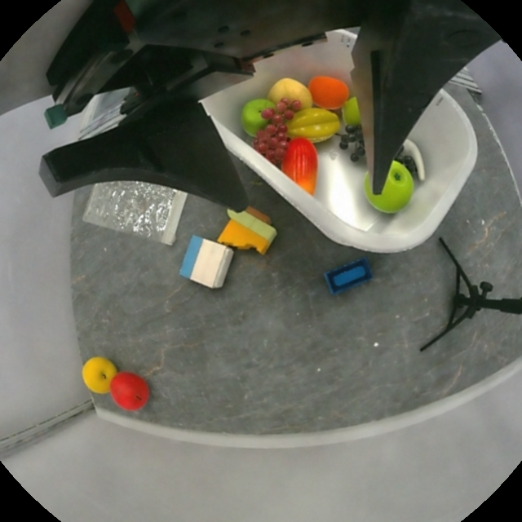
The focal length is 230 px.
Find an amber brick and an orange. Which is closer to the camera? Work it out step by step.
Amber brick: at (236, 232), depth: about 32.1 cm
Orange: at (330, 97), depth: about 29.1 cm
Depths: 29.1 < 32.1
Closer: orange
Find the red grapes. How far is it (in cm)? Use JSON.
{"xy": [272, 143], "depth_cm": 30.1}
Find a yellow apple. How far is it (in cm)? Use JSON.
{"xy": [99, 372], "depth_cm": 31.9}
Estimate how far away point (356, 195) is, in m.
0.327
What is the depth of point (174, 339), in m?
0.356
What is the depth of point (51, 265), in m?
0.402
